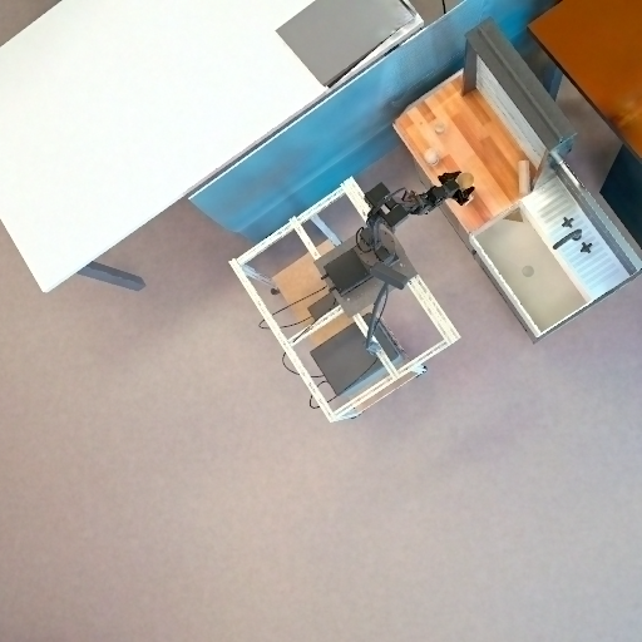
How far back from the lens is the flat grey rectangle near [327, 58]? A rough figure will do. Reply in plain English.
Answer:
The flat grey rectangle near [327, 58] sits about 217 cm away.
I need to know which is nearer the camera, point [364, 267] or point [282, 251]. Reply in plain English.
Answer:
Point [364, 267], by the look of it.
depth of point [212, 251]
A rough figure will do. Reply in plain English.
Answer:
That's 294 cm.
How far away does point [587, 403] sit from the point where this was shot? A rough figure will do. Reply in plain English.
Answer:
Maybe 266 cm.
depth of point [262, 166]
A rough figure will do. Reply in plain English.
Answer:
Estimated at 225 cm.
How far into the scene is point [345, 267], counting from the camera? A rough figure will do. Reply in plain English.
Answer:
Depth: 216 cm.
